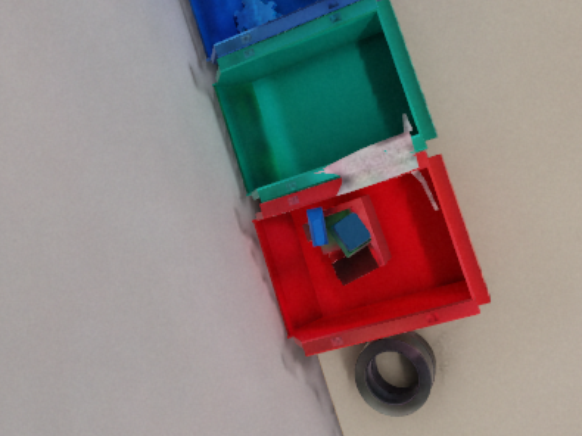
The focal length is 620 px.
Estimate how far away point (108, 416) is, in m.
0.297
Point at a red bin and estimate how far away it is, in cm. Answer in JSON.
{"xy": [442, 258], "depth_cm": 52.6}
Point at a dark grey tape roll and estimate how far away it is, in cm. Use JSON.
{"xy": [404, 405], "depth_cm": 49.7}
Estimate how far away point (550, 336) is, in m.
0.503
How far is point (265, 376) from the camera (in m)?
0.464
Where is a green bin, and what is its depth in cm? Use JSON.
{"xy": [355, 102], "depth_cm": 55.0}
